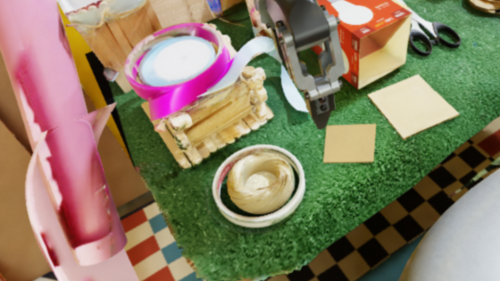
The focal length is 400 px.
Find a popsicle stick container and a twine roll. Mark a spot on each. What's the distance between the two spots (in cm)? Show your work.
Popsicle stick container: at (116, 1), depth ≈ 43.0 cm
Twine roll: at (254, 172), depth ≈ 40.5 cm
Gap across the image ≈ 23.7 cm
Depth gap = 43.0 - 40.5 = 2.5 cm
Distance = √(gap across the image² + depth gap²) = √(23.7² + 2.5²) = 23.8 cm
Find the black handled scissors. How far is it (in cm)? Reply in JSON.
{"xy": [430, 27], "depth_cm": 52.9}
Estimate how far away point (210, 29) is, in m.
0.429
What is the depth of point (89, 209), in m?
0.467
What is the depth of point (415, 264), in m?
0.401
